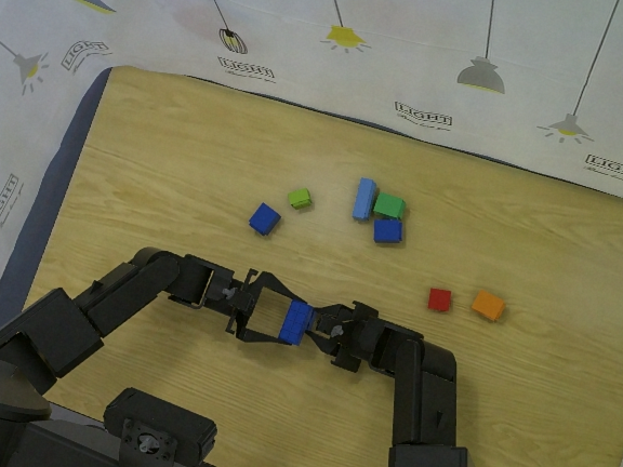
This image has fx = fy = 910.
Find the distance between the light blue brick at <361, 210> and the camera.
Close to 1.44 meters.

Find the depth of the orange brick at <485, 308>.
About 1.38 meters from the camera.

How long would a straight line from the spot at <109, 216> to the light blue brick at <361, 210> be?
I get 0.43 meters.

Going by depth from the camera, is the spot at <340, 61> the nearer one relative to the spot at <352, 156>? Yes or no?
Yes.

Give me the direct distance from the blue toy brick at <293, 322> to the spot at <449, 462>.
Around 0.33 meters, point to point.

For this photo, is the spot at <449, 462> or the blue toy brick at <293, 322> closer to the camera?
the spot at <449, 462>

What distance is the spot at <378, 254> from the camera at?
Maybe 1.45 meters.

